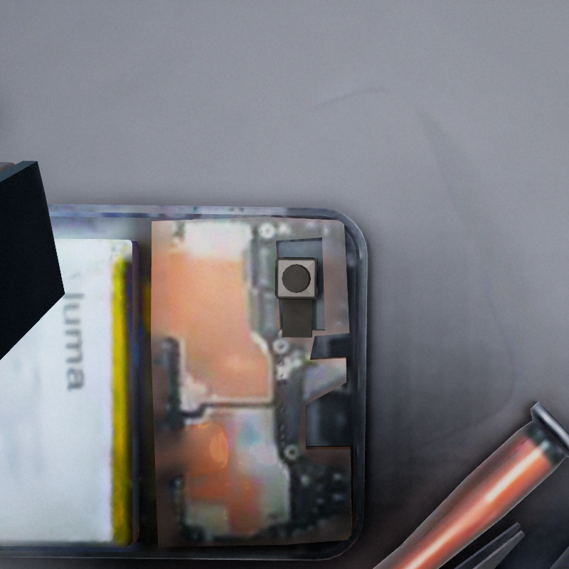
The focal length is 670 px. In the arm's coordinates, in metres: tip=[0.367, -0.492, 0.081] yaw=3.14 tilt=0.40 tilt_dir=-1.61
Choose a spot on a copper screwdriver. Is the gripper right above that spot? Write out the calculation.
Copper screwdriver: at (493, 474)
Going straight down, the gripper lands at: (378, 243)
Error right in the image: about 0.024 m
Error up in the image: about -0.047 m
Image right, in the arm's axes = (cos(yaw), sin(yaw)) = (cos(3.14), sin(3.14)) = (-1.000, 0.002)
Image up, in the arm's axes = (-sin(yaw), cos(yaw)) = (-0.002, -1.000)
Move = error right * image right + error up * image up = 0.024 * (-1.000, 0.002) + (-0.047) * (-0.002, -1.000) = (-0.024, 0.047) m
Goal = tip + move = (0.367, -0.492) + (-0.024, 0.047) = (0.343, -0.445) m
Distance to move = sqrt((-0.024)^2 + 0.047^2) = 0.053 m
Lined up (within 0.02 m)? 0.053 >= 0.02, so no
